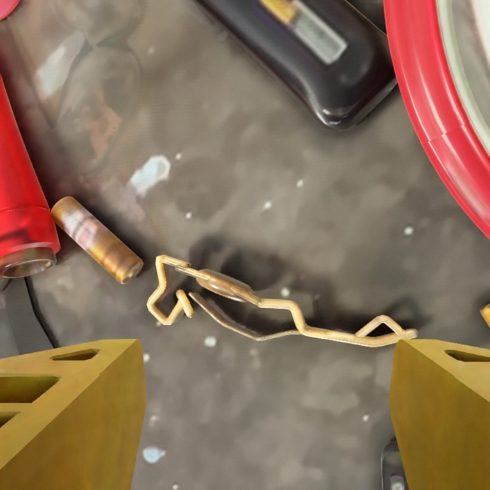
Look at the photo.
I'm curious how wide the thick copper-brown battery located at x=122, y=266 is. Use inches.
0.5 in
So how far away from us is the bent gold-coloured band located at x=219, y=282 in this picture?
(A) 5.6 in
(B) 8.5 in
(B) 8.5 in
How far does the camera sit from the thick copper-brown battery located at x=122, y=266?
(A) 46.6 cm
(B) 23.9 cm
(B) 23.9 cm
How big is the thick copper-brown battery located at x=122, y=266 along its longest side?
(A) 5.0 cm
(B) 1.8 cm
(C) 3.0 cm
(A) 5.0 cm
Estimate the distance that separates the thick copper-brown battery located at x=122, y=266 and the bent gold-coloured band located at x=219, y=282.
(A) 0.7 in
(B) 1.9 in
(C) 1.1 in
(B) 1.9 in
